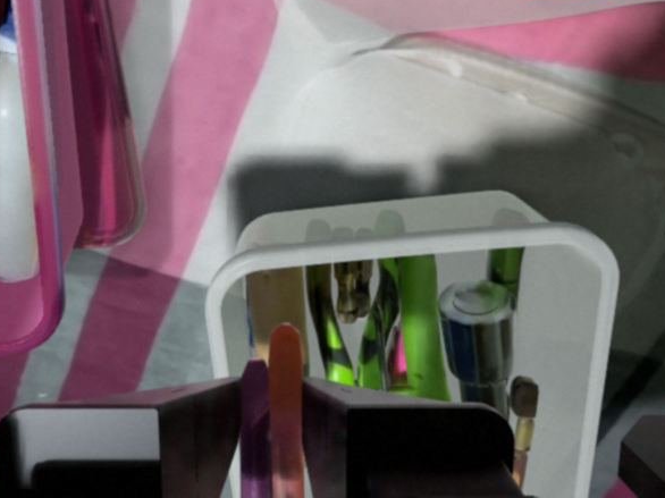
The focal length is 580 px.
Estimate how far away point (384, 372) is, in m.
0.28
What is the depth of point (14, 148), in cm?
20.9
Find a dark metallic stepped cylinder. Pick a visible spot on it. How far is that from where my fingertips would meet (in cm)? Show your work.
Where the fingertips would meet: pixel (277, 389), depth ≈ 17.2 cm
Dark metallic stepped cylinder: pixel (462, 309), depth ≈ 25.5 cm
Forward = object depth - fingertip depth = 25.5 - 17.2 = 8.3 cm
Right of the fingertips ≈ 7.8 cm
Down from the fingertips ≈ -1.2 cm
Total distance = sqrt(forward^2 + right^2 + down^2) = sqrt(8.3^2 + 7.8^2 + (-1.2)^2) = 11.5 cm
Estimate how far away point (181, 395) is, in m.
0.12
